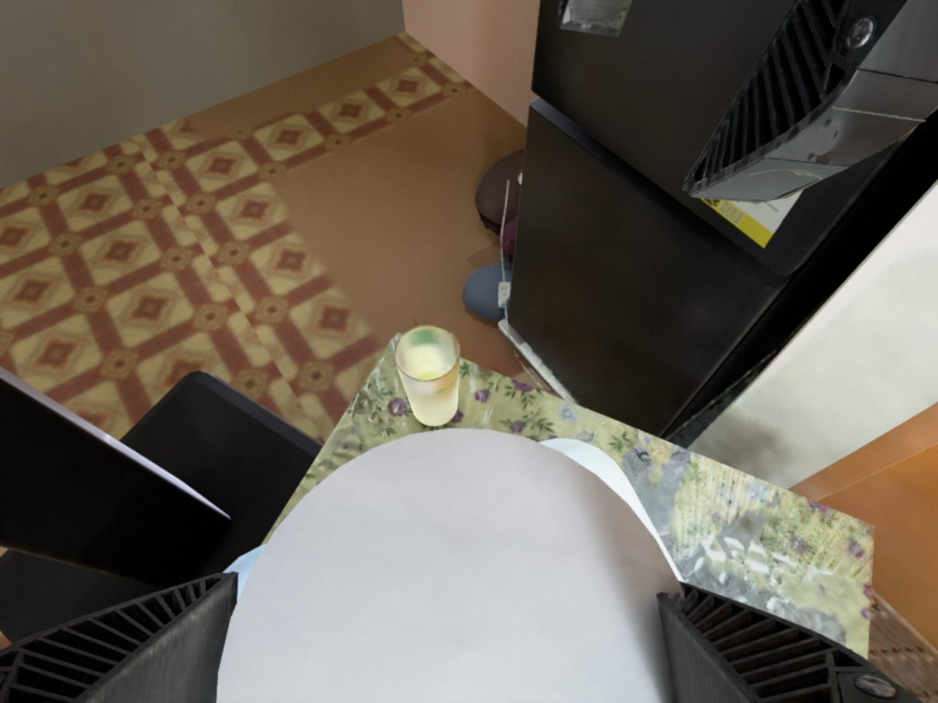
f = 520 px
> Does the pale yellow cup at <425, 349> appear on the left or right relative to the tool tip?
Left
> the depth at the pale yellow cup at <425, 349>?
About 581 millimetres
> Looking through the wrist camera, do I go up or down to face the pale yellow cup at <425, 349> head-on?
Up
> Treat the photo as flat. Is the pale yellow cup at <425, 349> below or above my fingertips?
Above
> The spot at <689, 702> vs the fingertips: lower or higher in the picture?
Lower
